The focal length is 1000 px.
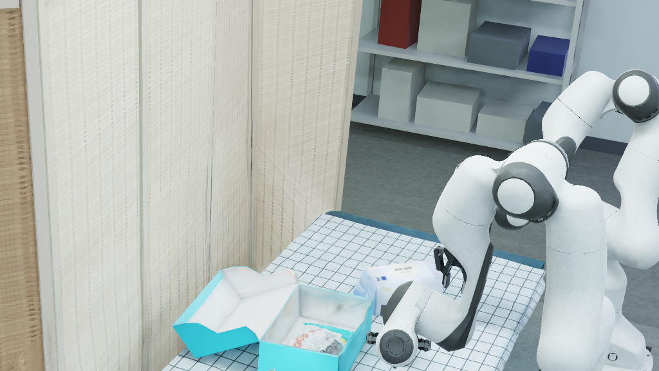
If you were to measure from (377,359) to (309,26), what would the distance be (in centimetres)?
129.7

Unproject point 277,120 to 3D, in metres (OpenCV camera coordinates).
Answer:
(-0.171, -0.214, 3.316)

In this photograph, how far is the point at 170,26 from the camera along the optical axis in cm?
230.9

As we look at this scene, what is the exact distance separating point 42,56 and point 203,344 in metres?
0.885

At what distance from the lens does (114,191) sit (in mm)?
2126

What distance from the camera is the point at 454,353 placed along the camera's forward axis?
96.87 inches

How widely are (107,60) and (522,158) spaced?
836 millimetres

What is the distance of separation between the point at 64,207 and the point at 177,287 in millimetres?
795

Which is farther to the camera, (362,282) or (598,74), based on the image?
(362,282)

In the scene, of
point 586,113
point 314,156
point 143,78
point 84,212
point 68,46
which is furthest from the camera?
point 314,156

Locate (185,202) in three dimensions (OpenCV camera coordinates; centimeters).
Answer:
(-37.6, 4.4, 261.0)

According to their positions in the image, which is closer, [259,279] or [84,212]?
[84,212]

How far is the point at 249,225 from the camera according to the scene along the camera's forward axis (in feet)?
10.998

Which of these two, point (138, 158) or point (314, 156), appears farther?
point (314, 156)

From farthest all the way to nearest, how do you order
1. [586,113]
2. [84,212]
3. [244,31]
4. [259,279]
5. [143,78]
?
1. [244,31]
2. [259,279]
3. [586,113]
4. [143,78]
5. [84,212]

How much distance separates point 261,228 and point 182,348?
74.3cm

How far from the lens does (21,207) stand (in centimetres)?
179.2

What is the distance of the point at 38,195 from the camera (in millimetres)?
1793

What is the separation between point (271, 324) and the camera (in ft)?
7.714

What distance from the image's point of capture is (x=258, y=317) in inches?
95.61

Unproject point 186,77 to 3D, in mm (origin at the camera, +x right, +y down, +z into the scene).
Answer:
(-351, -264, 2461)

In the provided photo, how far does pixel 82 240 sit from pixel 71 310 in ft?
0.462

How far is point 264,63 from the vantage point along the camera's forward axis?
317.6 centimetres
